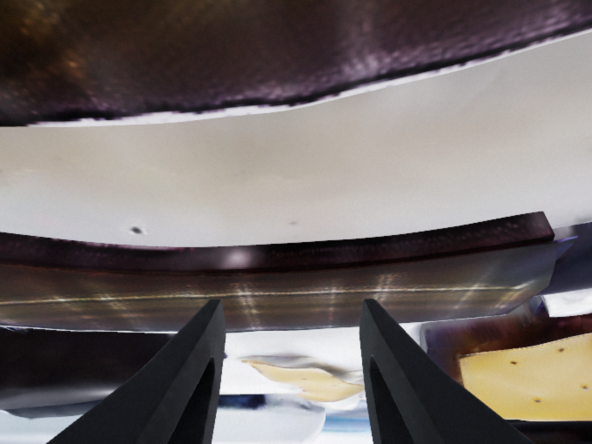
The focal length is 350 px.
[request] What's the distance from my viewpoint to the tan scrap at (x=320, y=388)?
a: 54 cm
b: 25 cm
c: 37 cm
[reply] a
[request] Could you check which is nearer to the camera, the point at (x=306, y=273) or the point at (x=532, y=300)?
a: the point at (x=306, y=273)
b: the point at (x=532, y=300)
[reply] a
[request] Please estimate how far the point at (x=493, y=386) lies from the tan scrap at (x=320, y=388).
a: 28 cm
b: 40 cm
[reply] a
